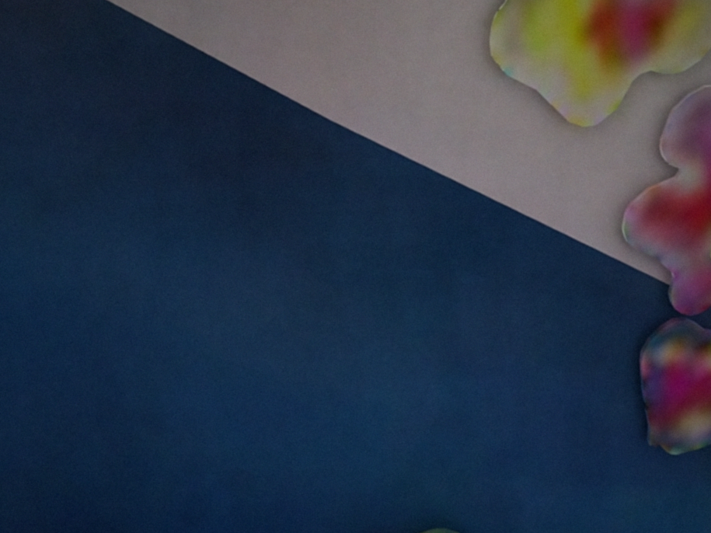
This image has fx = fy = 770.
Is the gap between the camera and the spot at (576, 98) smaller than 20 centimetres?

yep

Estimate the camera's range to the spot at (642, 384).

Estimated at 11.8 centimetres.

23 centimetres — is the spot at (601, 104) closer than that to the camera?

yep

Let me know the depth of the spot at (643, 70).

I'd estimate 10.2 centimetres.

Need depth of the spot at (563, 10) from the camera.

Looks like 10.0 centimetres.

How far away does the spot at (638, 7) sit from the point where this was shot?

It's about 9.9 centimetres away.

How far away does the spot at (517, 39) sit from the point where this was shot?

That's 10.2 centimetres.

